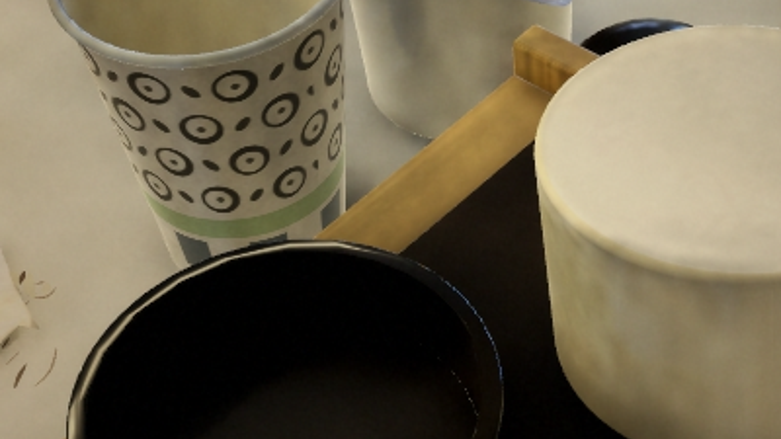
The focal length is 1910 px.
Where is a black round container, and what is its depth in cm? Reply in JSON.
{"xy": [352, 406], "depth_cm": 32.9}
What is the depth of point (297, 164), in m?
0.57
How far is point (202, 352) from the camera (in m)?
0.34
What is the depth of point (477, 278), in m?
0.35
